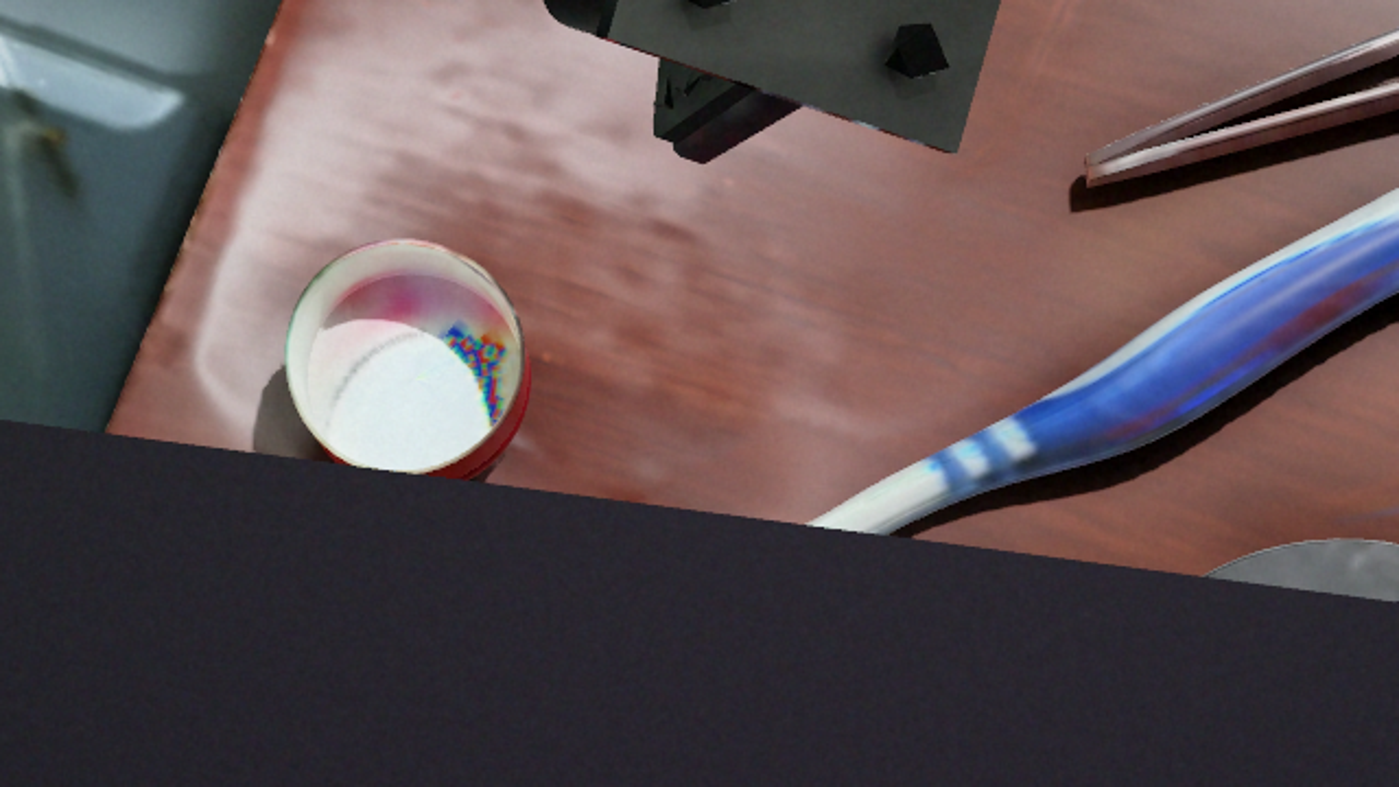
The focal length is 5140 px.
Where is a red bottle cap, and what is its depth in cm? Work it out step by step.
Position in the image: (422, 353)
Opposite edges: (286, 339), (531, 371)
Apparent size = sqrt((531 - 286)**2 + (371 - 339)**2) = 247 px
Real size ~ 3.2 cm
Distance from the camera = focal length * real size / apparent size = 5140 * 3.2 / 247 = 66.6 cm
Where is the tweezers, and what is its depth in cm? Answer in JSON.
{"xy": [1146, 160], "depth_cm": 65.7}
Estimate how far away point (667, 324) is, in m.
0.664
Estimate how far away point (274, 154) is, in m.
0.670
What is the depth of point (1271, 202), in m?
0.664
